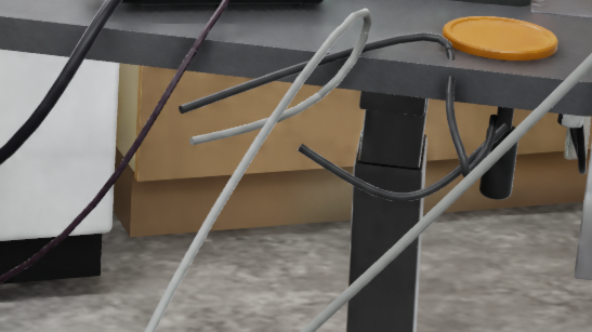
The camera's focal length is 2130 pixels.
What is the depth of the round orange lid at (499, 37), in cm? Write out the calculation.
Actual span ≈ 6.8 cm
Edges: (442, 32), (557, 44)
Apparent span = √((557 − 442)² + (44 − 32)²) = 116 px
Depth = focal length × actual span ÷ apparent span = 2130 × 6.8 ÷ 116 = 124.9 cm
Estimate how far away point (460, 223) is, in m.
3.153
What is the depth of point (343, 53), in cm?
123.9
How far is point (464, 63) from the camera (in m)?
1.244
